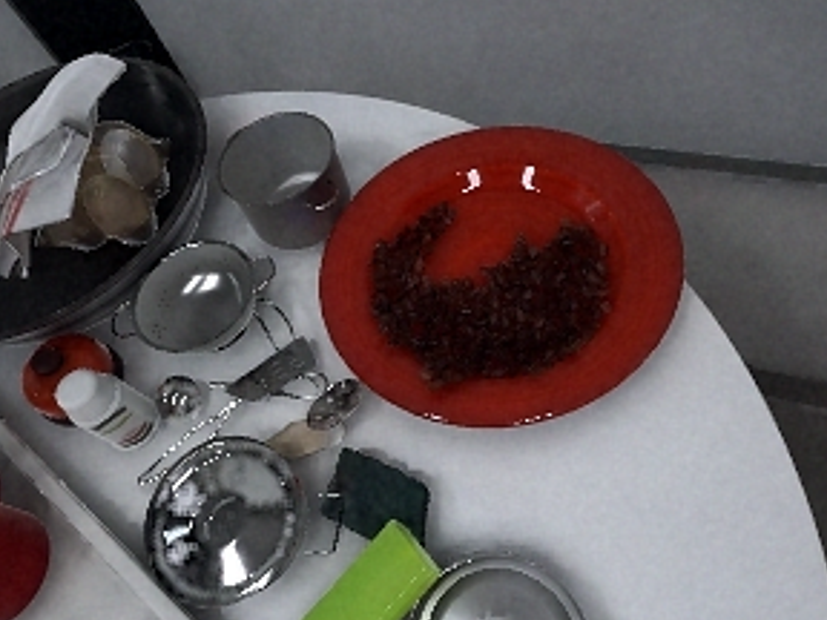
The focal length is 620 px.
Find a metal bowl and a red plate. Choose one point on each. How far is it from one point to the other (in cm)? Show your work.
Metal bowl: at (199, 276), depth ≈ 49.9 cm
Red plate: at (475, 165), depth ≈ 50.0 cm
Difference across the image ≈ 24.1 cm
Depth difference = 50.0 - 49.9 = 0.1 cm
Straight-line distance = √(difference across the image² + depth difference²) = √(24.1² + 0.1²) = 24.1 cm
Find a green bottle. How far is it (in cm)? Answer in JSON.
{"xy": [380, 607], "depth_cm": 33.7}
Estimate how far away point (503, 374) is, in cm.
41.2
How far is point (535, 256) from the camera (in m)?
0.45
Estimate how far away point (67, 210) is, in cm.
45.3
